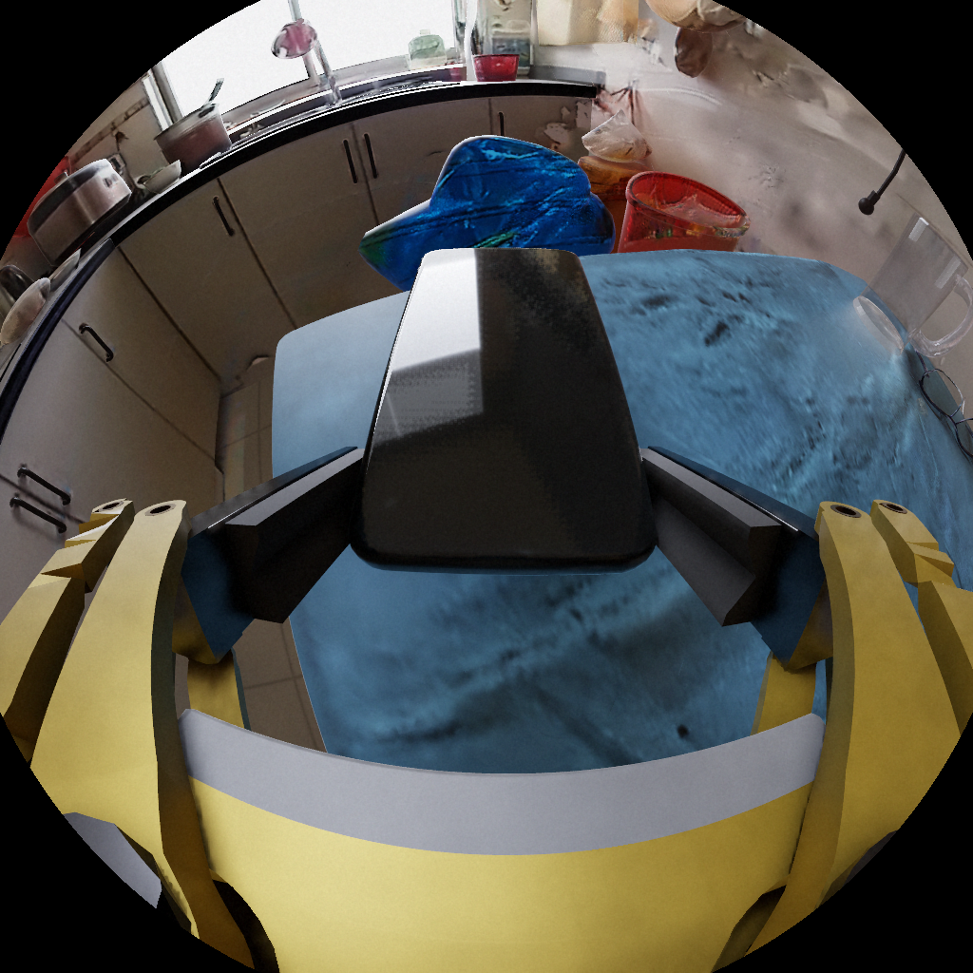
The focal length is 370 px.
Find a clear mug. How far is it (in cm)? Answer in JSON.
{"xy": [868, 314], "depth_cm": 20.7}
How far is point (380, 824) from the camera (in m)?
0.013
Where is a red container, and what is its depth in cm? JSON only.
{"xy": [490, 70], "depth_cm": 55.4}
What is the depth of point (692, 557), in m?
0.072
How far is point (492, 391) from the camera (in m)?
0.111
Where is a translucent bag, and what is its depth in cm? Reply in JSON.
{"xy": [615, 145], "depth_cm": 55.5}
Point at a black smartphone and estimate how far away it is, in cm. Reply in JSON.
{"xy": [538, 462], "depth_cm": 9.8}
